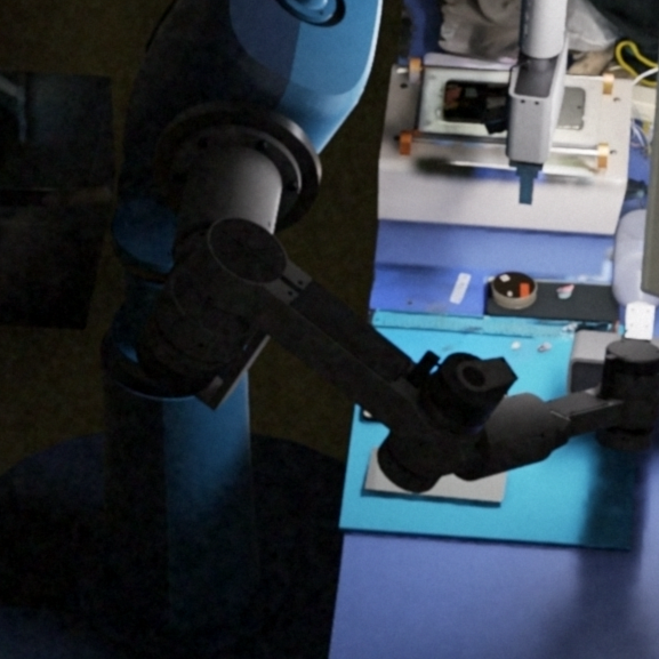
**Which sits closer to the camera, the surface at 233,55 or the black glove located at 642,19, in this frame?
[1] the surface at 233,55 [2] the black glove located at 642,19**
[1] the surface at 233,55

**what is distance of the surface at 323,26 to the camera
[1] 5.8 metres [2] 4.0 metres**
[2] 4.0 metres

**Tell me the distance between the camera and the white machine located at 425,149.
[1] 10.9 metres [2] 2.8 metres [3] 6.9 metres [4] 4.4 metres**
[4] 4.4 metres

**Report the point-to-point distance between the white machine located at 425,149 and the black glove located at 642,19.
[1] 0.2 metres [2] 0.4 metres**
[2] 0.4 metres

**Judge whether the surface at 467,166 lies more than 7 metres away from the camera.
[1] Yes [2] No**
[2] No

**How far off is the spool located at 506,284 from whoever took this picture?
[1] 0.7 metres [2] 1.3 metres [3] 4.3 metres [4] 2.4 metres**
[3] 4.3 metres

